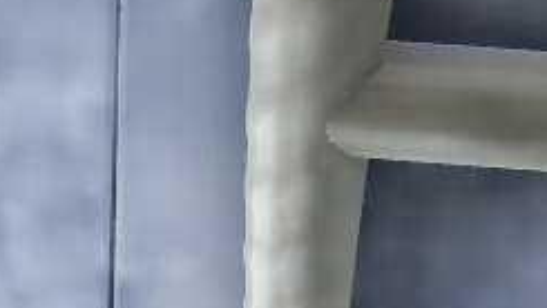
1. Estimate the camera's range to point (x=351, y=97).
about 2.5 in
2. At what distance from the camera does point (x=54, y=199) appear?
about 3.6 in
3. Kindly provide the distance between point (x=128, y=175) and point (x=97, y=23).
about 0.7 in
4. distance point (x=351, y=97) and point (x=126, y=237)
about 1.6 in
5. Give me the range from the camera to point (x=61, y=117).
about 3.3 in
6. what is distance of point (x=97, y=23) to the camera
about 3.1 in
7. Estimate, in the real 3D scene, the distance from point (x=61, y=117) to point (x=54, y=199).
about 0.4 in
